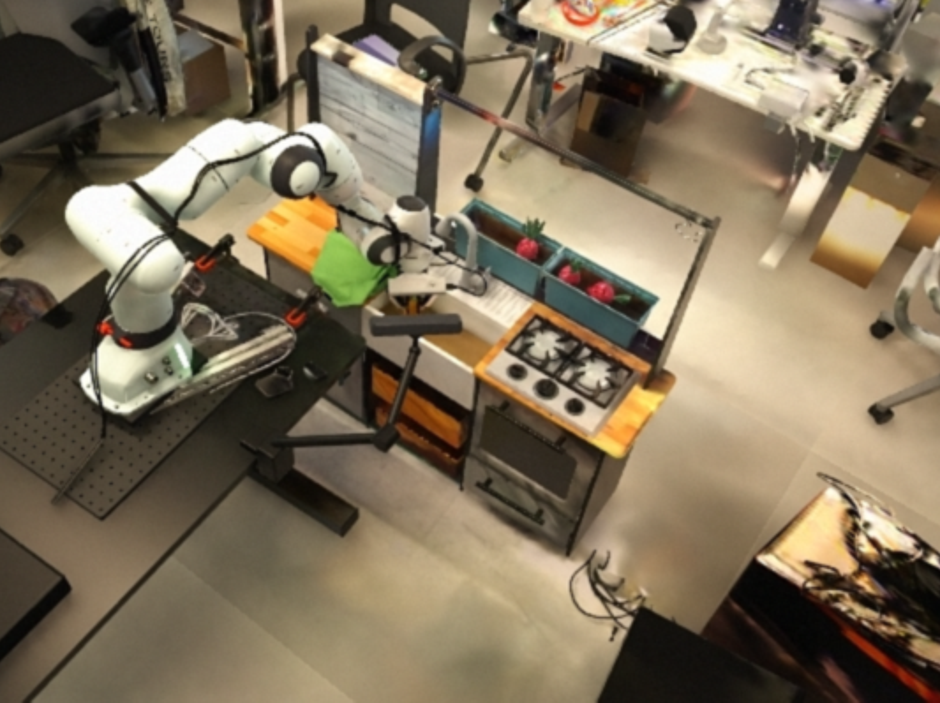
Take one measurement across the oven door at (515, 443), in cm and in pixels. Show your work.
Actual size ≈ 33.2 cm
Opposite edges: (474, 419), (588, 486)
Size in pixels = sqrt((588 - 474)^2 + (486 - 419)^2) = 132 px
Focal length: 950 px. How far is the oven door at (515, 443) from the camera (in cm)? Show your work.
Depth = focal length * actual size / size in pixels = 950 * 33.2 / 132 = 238.9 cm
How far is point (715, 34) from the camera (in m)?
3.064
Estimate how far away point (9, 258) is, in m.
3.098
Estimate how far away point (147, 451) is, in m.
1.861
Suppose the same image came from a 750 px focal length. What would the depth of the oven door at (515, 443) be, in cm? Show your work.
Depth = focal length * actual size / size in pixels = 750 * 33.2 / 132 = 188.6 cm
